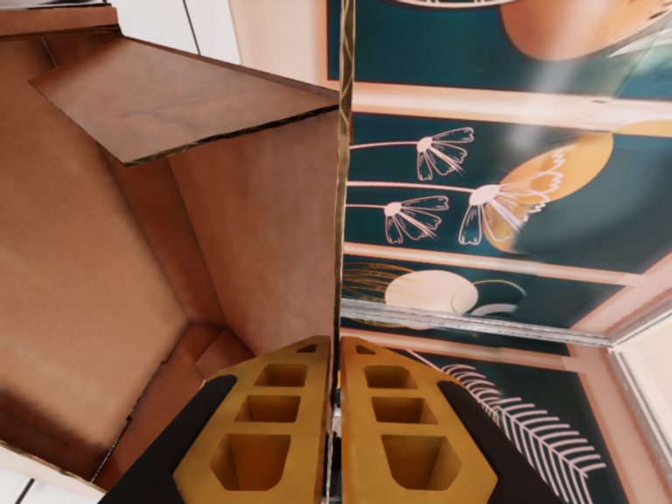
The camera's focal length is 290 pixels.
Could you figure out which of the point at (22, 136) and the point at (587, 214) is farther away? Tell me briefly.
Looks like the point at (587, 214).

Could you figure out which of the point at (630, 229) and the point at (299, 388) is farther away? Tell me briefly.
Looks like the point at (630, 229).

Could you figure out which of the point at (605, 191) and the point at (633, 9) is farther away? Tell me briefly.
Looks like the point at (605, 191).

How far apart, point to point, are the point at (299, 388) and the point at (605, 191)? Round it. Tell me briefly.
Roughly 67 centimetres.

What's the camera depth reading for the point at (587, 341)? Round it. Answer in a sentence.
That's 82 centimetres.

